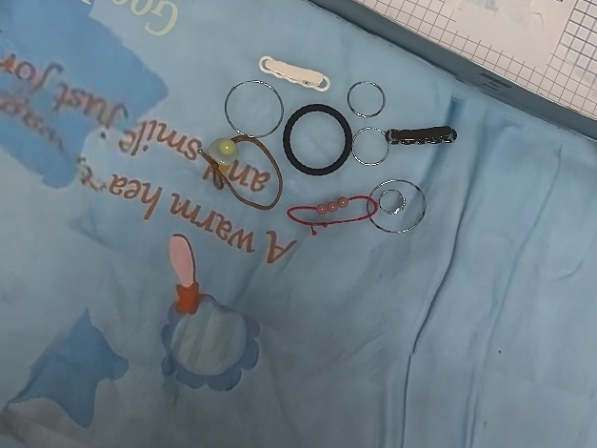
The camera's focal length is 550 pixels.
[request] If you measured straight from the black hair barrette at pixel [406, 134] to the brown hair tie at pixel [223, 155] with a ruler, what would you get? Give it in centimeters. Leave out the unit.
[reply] 14.4
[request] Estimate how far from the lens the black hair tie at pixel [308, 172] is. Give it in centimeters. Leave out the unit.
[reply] 42.7
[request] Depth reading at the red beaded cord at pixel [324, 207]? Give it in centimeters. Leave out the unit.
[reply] 42.1
